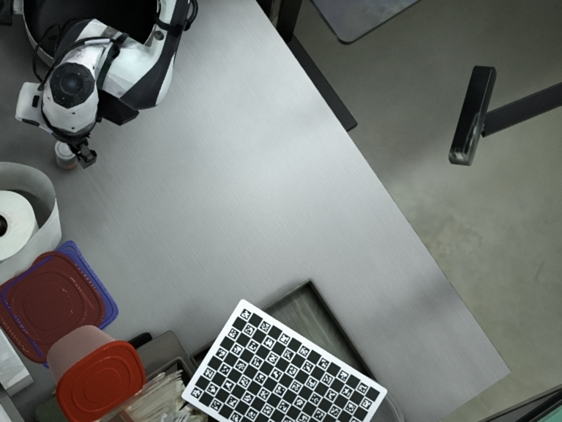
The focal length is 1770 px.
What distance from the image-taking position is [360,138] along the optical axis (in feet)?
13.853

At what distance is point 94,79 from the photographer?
2789 mm

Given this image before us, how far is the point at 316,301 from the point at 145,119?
0.458m

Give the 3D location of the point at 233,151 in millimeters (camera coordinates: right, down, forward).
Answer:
(-87, -110, 3248)

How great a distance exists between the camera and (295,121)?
3.269 meters

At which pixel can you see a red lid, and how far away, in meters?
(58, 280), 3.087 meters

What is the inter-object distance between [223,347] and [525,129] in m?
1.452

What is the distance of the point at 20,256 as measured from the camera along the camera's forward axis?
2.933 metres

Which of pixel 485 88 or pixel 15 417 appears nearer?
pixel 485 88

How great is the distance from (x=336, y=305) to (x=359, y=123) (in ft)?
3.599

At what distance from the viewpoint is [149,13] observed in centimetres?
327.8

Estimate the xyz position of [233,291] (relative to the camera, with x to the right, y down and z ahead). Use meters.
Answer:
(-0.087, 0.146, 3.194)

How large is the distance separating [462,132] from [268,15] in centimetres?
125.1

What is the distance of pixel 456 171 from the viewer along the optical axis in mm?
4225

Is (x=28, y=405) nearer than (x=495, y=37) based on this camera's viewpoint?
Yes

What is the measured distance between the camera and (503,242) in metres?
4.198

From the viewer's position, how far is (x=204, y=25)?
3293mm

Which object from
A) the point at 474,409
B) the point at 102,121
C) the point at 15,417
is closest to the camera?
the point at 15,417
